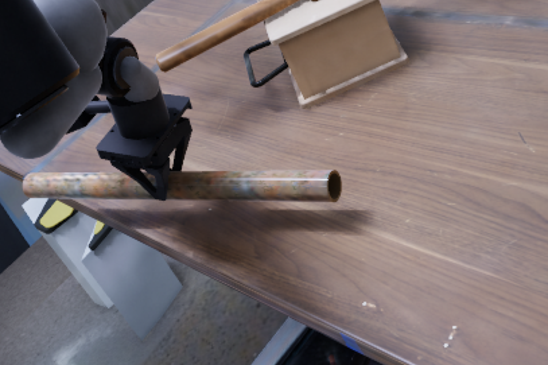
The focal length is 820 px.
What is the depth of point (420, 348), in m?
0.695
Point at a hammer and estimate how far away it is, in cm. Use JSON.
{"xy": [234, 23], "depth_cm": 102.6}
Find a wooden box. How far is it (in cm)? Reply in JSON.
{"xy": [349, 10], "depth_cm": 99.0}
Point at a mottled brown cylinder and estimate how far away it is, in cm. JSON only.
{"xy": [203, 185], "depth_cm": 89.4}
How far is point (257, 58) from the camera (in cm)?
121.1
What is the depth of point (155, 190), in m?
0.926
